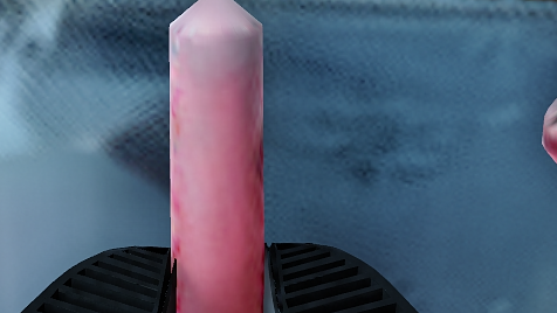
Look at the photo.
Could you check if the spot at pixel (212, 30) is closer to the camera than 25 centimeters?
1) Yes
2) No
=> 1
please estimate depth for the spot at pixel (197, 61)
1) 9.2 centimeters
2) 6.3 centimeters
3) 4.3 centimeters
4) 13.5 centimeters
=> 4
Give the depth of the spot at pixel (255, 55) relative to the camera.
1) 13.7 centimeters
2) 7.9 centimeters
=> 1
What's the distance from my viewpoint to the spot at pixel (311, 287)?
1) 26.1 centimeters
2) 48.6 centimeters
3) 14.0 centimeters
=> 3
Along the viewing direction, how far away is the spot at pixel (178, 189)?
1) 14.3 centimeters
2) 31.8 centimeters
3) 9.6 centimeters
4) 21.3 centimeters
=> 1
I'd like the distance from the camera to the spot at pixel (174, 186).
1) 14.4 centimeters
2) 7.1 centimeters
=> 1
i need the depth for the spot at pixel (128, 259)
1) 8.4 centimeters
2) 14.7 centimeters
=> 2
